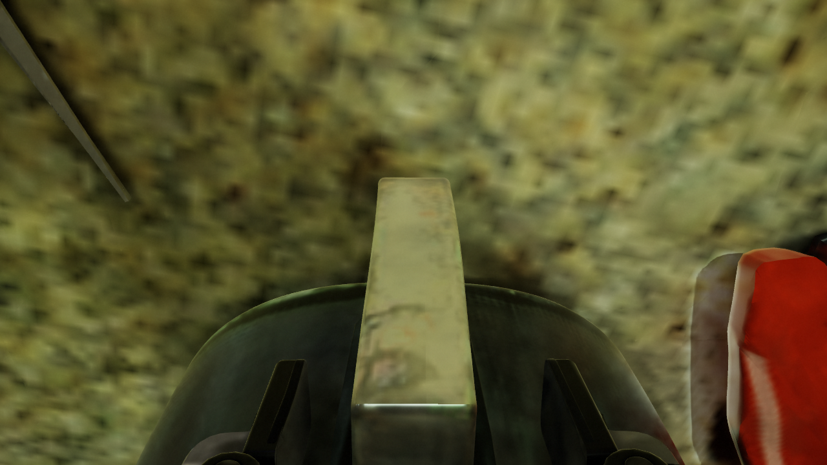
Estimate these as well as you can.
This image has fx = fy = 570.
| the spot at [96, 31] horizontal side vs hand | Left |
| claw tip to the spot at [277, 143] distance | 158 millimetres |
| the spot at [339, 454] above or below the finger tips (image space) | Below |
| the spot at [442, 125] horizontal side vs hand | Right |
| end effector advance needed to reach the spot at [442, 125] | 135 millimetres |
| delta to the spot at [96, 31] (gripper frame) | 140 millimetres to the left / 93 millimetres up / 125 millimetres forward |
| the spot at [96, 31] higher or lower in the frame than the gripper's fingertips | Higher |
